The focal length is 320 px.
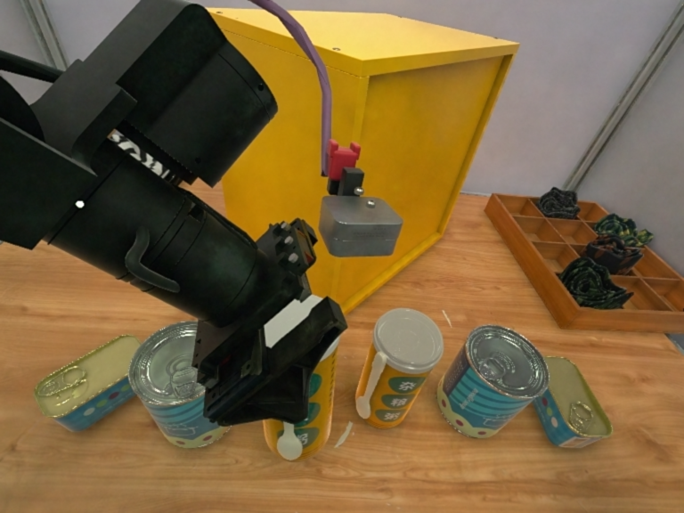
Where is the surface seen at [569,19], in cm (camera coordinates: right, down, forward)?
(44.1, -46.0, 62.9)

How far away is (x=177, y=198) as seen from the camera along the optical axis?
0.557 ft

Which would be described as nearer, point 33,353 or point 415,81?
point 415,81

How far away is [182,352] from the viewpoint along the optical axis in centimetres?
31.4

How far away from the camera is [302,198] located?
0.372 m

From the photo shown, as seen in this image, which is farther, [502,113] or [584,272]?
[502,113]

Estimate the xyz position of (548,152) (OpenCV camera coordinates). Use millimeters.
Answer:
(514, -258, 808)

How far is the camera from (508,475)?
1.188 ft

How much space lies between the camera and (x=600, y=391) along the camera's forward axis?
455 millimetres

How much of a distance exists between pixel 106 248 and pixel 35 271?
502 mm

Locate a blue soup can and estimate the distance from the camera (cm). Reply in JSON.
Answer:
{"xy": [484, 397], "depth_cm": 33.3}

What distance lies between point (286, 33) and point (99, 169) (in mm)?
231

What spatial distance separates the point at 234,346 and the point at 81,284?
17.45 inches

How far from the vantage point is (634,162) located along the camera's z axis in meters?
0.709

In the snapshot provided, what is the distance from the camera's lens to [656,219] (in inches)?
25.67

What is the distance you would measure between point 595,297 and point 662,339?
0.513 ft

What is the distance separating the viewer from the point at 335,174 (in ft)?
0.676

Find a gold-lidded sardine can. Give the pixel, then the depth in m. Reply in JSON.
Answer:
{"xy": [101, 379], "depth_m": 0.342}
